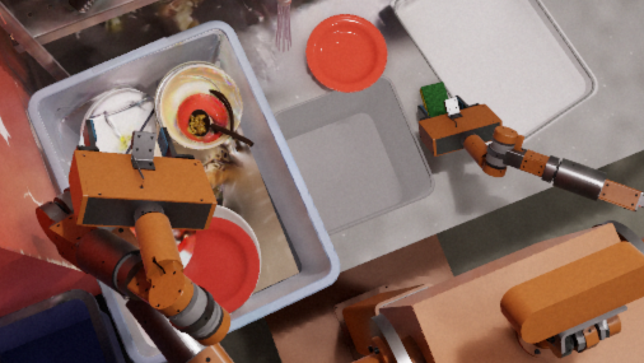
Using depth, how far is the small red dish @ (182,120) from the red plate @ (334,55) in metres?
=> Around 0.43 m.
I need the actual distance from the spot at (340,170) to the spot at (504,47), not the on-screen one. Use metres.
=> It's about 0.51 m.
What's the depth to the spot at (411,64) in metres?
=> Roughly 1.86 m.
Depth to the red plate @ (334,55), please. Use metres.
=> Roughly 1.84 m from the viewpoint.
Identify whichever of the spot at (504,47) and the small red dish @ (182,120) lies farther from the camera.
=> The spot at (504,47), I'd say.
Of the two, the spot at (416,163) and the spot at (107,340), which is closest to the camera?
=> Going with the spot at (107,340).
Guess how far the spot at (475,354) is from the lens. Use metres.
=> It's about 0.92 m away.
